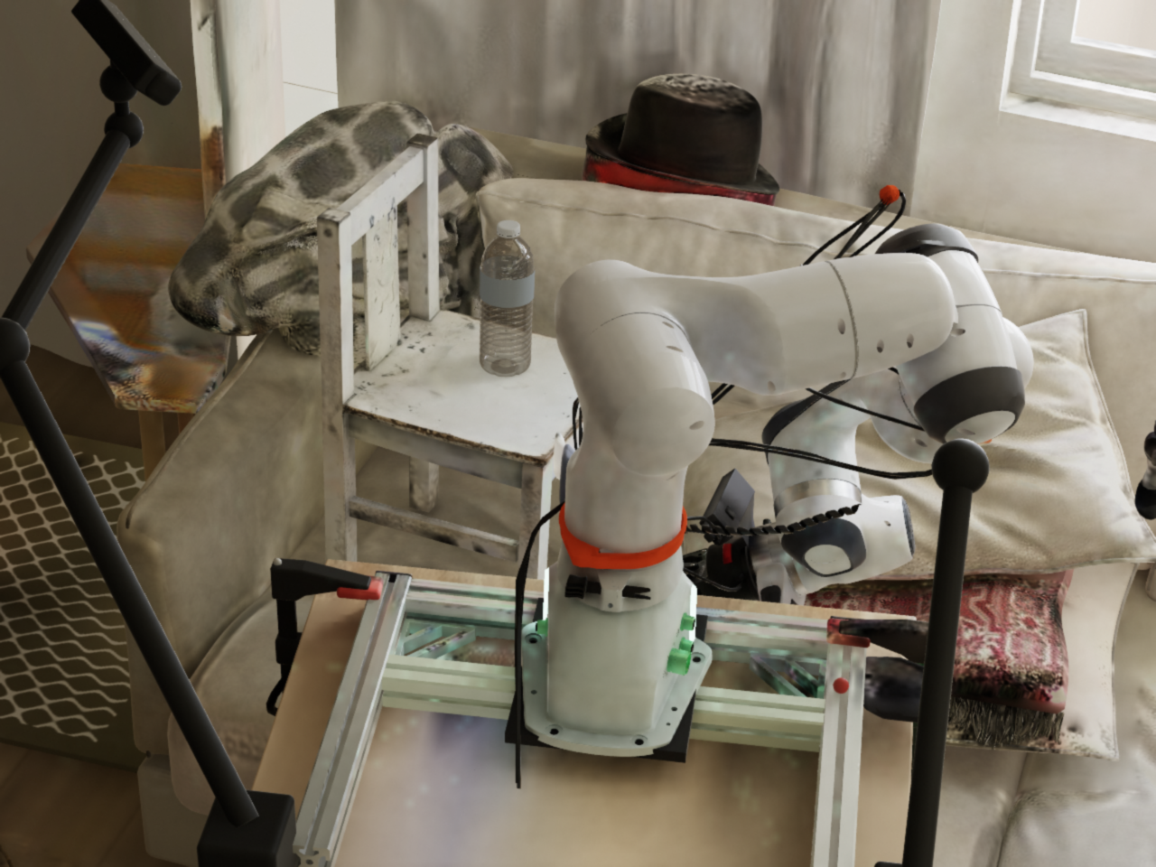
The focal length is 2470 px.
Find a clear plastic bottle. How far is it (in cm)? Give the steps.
Position in the image: (508, 350)
Edge pixels: (480, 305), (532, 305)
Size in pixels = 532 - 480 = 52 px
True size ≈ 6.3 cm
Depth = focal length · true size / size in pixels = 2470 · 6.3 / 52 = 299.2 cm
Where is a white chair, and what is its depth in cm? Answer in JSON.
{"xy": [425, 393], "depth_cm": 298.7}
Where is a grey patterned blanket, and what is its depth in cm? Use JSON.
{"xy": [329, 173], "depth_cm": 326.0}
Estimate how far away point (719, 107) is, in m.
3.243
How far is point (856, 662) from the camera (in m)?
2.412
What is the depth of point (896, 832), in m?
2.275
